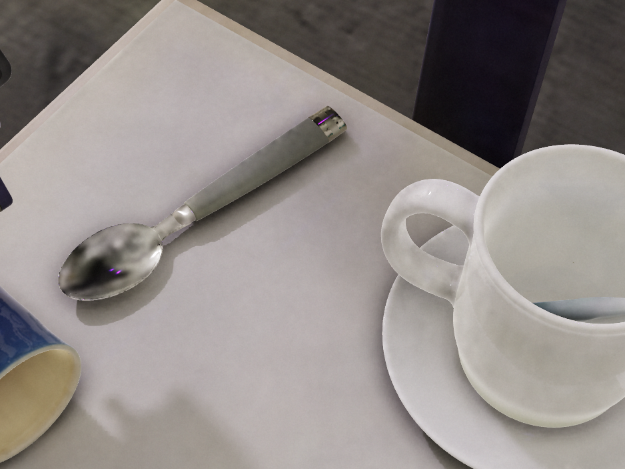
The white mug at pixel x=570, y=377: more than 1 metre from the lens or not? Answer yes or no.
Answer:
no
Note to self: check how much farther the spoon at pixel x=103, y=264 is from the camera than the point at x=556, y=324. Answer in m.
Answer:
0.121 metres
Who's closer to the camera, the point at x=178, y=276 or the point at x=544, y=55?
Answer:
the point at x=178, y=276
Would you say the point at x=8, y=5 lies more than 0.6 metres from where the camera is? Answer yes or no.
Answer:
yes
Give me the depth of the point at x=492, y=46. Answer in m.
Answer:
0.939 metres
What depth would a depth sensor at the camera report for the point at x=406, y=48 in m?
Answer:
1.311 metres
